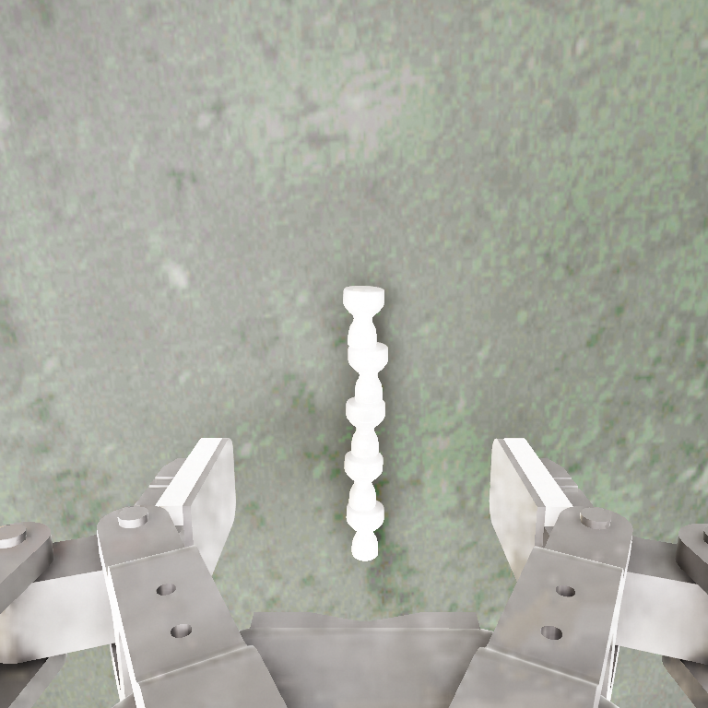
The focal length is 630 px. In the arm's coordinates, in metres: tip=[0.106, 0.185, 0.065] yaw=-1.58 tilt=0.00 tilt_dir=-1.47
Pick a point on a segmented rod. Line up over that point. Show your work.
Segmented rod: pixel (370, 399)
Spot straight below the gripper: (361, 441)
Gap right in the image ≈ 0.003 m
Gap up in the image ≈ 0.012 m
Image right, in the arm's axes = (cos(yaw), sin(yaw)) = (cos(-1.58), sin(-1.58)) = (-0.009, -1.000)
Image up, in the arm's axes = (-sin(yaw), cos(yaw)) = (1.000, -0.009)
Move = gap right × image right + gap up × image up = 0.003 × (-0.009, -1.000) + 0.012 × (1.000, -0.009) = (0.012, -0.003) m
Target = tip + move = (0.106, 0.185) + (0.012, -0.003) = (0.118, 0.182) m
Distance to move = √(0.012² + (-0.003)²) = 0.012 m
Lined up already (within 0.02 m)? 0.012 < 0.02, so yes
